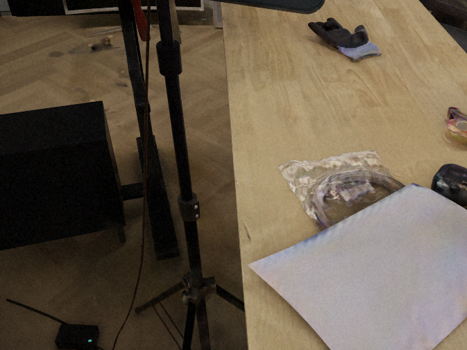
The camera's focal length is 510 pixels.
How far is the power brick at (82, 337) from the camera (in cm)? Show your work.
Physical size ≈ 10.1 cm
Edges: (56, 336), (98, 338)
Size in pixels = √((98 - 56)² + (338 - 336)²) = 42 px
Depth = focal length · physical size / size in pixels = 510 · 10.1 / 42 = 122.6 cm
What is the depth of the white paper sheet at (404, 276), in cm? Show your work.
Physical size ≈ 18.2 cm
Edges: (347, 218), (455, 327)
Size in pixels = √((455 - 347)² + (327 - 218)²) = 153 px
Depth = focal length · physical size / size in pixels = 510 · 18.2 / 153 = 60.7 cm
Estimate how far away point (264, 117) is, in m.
0.891
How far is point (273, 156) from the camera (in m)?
0.803
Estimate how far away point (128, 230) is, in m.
1.596
